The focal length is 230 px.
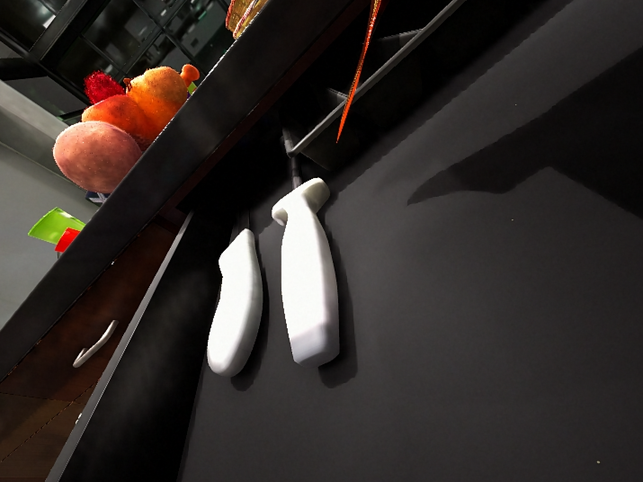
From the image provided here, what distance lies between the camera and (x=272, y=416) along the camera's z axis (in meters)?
0.108

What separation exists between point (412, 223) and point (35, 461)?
1.122 meters

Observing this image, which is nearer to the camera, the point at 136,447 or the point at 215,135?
the point at 136,447

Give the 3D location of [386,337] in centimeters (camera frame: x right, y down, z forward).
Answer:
(2.6, 3.9, 9.5)

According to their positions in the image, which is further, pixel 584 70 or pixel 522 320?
pixel 584 70

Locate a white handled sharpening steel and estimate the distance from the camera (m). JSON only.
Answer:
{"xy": [320, 328], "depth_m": 0.096}

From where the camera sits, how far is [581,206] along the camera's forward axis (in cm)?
7.9

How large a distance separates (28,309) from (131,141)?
0.864ft

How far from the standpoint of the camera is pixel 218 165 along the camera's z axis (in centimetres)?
38.9

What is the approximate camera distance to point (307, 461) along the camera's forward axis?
0.088 meters

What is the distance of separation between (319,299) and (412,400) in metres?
0.048

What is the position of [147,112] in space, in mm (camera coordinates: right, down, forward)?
(-211, -155, 272)

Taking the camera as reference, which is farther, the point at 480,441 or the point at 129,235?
the point at 129,235

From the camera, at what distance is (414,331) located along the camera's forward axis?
3.54 inches

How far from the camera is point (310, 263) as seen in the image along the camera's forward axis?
0.389 feet

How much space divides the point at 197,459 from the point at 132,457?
3.0cm

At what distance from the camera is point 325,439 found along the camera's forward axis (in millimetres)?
88

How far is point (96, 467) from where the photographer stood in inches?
4.10
